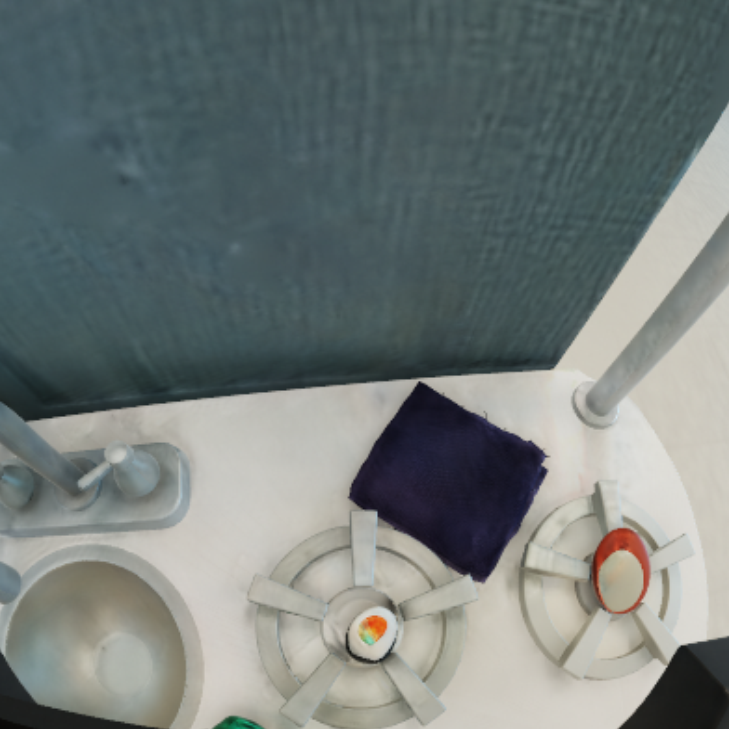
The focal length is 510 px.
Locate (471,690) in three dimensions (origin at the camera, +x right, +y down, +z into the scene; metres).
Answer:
(0.069, 0.198, 0.265)

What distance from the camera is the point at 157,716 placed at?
0.275m

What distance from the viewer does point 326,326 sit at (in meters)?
0.328

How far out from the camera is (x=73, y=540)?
300 mm

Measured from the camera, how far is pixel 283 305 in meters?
0.304

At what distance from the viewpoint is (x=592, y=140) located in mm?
208

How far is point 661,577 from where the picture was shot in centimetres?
30.6

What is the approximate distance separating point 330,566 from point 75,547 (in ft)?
0.588

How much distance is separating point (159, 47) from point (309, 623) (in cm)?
30.5

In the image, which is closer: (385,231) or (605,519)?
(385,231)

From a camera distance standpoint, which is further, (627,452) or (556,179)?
(627,452)

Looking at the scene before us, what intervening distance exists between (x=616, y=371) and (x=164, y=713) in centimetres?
39.7

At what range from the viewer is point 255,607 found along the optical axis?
28.7 cm

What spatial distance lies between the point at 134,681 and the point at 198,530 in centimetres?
13.7

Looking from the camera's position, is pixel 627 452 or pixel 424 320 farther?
pixel 627 452

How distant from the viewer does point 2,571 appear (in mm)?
184

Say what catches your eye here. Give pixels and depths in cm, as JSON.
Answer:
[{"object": "purple cloth", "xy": [477, 495], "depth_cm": 32.9}, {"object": "tap handle", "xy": [129, 467], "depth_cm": 28.4}, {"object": "sushi roll", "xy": [380, 633], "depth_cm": 24.5}]

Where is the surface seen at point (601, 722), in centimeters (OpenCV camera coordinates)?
(16.1, 22.7, 25.2)
